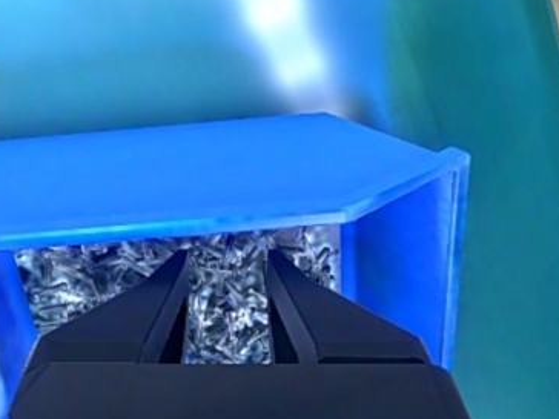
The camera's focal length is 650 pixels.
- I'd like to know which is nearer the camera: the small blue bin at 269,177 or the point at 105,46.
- The small blue bin at 269,177.
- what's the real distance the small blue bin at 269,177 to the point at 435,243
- 4.8 centimeters.
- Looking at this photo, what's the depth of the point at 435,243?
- 16.5 centimeters.
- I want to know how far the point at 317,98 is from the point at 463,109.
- 4.3 centimeters.
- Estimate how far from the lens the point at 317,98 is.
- 18.7 centimeters.
